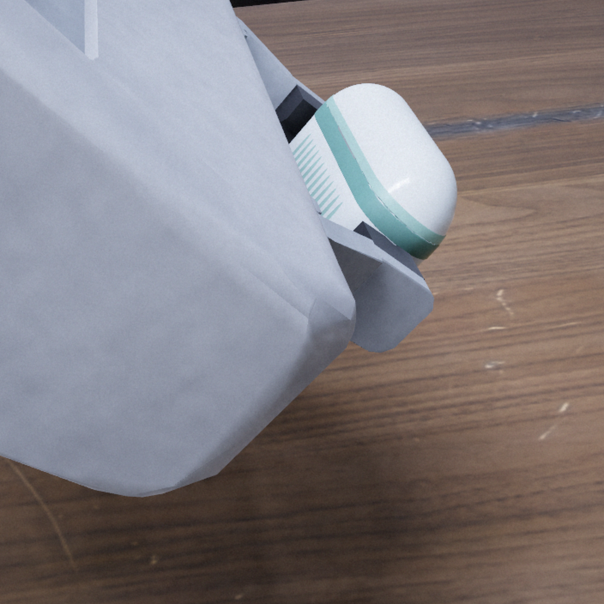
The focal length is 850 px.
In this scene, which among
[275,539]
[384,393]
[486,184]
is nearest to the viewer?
[275,539]

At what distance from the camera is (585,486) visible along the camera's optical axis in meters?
0.305

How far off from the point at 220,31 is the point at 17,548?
0.214 m

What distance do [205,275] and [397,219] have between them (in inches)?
3.67

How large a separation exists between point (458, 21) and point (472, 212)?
0.932ft

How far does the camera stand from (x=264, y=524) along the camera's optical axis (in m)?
0.300

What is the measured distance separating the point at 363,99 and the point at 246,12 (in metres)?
0.563

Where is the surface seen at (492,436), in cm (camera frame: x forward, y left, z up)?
(32.7, -7.3, -5.2)

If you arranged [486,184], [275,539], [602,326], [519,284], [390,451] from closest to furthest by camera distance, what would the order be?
[275,539] → [390,451] → [602,326] → [519,284] → [486,184]

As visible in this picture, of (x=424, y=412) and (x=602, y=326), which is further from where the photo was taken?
(x=602, y=326)

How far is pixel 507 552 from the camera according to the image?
285mm

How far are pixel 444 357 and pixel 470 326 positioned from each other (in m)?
0.024

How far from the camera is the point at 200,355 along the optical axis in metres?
0.092

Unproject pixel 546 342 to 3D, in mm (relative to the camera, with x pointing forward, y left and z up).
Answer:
(367, -105, -18)

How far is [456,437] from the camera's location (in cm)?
32.7

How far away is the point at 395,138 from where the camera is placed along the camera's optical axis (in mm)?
183

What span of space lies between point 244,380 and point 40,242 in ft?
0.089

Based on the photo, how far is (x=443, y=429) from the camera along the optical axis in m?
0.331

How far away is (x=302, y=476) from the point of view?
12.45 inches

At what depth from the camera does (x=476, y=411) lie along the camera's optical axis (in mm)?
338

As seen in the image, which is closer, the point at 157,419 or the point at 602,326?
the point at 157,419

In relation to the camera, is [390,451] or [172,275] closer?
[172,275]

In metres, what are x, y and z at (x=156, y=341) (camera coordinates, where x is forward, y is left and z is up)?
(0.090, 0.015, -0.004)
